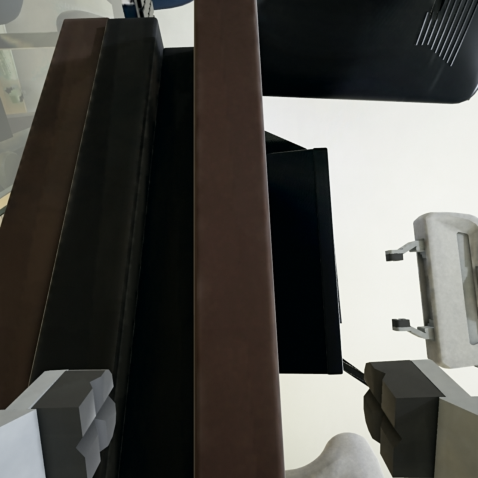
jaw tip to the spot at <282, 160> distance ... 0.43 meters.
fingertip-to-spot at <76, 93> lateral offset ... Left by 0.11 meters.
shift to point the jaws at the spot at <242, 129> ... Right by 0.00 meters, up by 0.07 meters.
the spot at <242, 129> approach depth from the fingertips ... 0.06 meters.
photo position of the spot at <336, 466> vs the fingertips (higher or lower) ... Lower.
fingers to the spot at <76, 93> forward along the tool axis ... 0.16 meters.
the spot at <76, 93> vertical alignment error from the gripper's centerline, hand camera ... Up by 0.11 meters.
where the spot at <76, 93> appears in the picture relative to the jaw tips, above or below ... Above.
